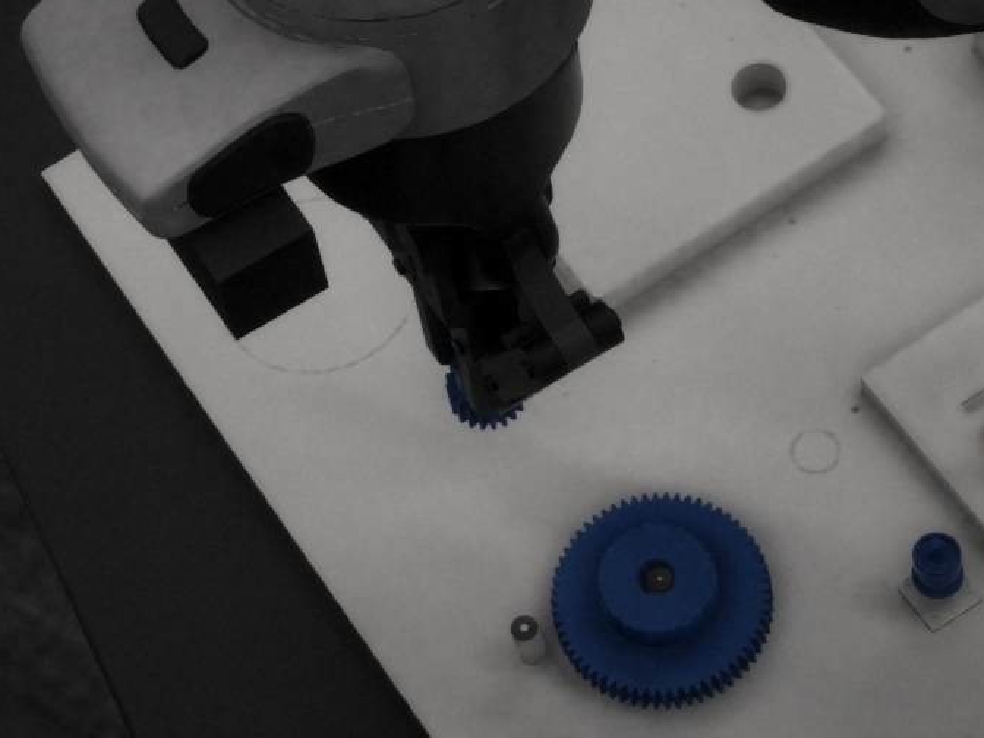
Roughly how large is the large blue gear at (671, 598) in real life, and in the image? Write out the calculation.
True span ~ 6.2 cm
Opposite edges: (555, 627), (769, 574)
Span in the image = sqrt((769 - 555)**2 + (627 - 574)**2) = 220 px
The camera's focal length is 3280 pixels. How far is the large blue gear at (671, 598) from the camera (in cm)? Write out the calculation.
Distance = focal length * true span / span in the image = 3280 * 6.2 / 220 = 92.4 cm
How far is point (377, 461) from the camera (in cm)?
96.8
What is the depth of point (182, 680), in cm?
95.0
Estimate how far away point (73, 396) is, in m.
1.003
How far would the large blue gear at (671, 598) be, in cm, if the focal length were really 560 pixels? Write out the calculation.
Distance = focal length * true span / span in the image = 560 * 6.2 / 220 = 15.8 cm
